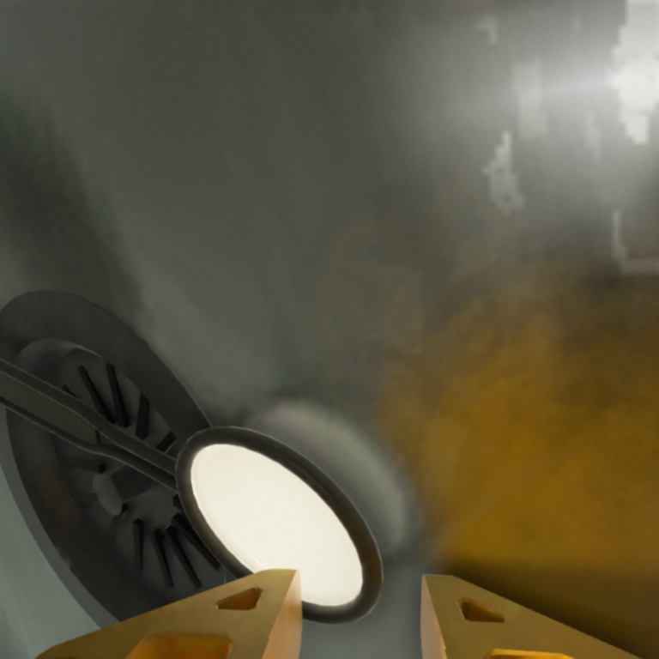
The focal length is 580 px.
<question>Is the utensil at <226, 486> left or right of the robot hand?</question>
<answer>left</answer>
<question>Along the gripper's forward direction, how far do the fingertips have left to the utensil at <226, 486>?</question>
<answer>21 millimeters</answer>
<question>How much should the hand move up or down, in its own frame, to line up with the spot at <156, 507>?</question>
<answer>down by 34 millimeters</answer>
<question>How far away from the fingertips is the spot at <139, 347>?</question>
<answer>65 millimeters</answer>
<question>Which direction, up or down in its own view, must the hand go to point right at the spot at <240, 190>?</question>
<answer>up</answer>
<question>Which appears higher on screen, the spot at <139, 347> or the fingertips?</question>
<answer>the spot at <139, 347></answer>
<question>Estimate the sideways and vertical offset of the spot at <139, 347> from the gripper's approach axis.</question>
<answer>left by 47 millimeters, up by 24 millimeters</answer>
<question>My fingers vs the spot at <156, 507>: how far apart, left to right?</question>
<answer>left by 57 millimeters</answer>
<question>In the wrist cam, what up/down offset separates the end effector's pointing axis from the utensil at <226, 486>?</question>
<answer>up by 4 millimeters</answer>
